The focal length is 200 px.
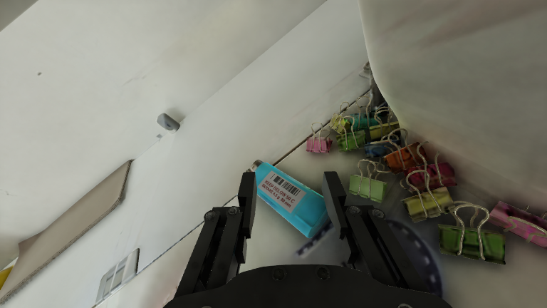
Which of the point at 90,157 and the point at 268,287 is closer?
the point at 268,287

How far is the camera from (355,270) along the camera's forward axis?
69mm

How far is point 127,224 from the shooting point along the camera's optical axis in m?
0.24

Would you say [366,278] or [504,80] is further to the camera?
[366,278]

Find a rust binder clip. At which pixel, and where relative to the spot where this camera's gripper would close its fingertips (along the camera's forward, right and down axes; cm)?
[397,160], offset (-0.9, 6.0, -1.5)

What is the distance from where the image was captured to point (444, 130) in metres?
0.08

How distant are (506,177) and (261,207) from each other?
0.430ft

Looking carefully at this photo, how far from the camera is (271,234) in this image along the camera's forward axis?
0.14 meters

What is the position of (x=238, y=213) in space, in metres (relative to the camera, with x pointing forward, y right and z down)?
(0.095, -0.017, 0.028)

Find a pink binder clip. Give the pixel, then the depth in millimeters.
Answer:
(506, 212), 82 millimeters

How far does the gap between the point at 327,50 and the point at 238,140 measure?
155 millimetres

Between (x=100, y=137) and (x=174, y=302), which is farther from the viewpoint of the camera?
(x=100, y=137)

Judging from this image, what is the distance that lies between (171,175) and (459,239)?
276 mm

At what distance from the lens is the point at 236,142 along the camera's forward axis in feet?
0.75

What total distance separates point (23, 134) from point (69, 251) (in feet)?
0.58

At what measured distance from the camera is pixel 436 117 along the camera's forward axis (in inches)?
2.87

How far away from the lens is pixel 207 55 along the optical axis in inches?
12.60

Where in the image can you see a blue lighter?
(288, 198)

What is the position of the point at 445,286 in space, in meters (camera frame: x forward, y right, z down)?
(0.085, 0.073, 0.056)

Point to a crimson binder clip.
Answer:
(439,170)

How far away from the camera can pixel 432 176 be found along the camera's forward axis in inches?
4.05

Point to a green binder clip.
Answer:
(489, 243)
